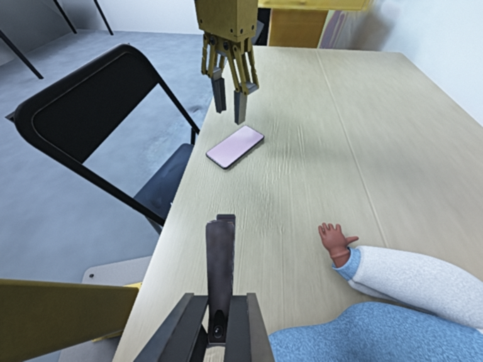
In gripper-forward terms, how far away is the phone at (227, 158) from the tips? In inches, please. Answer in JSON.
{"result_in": 12.1}

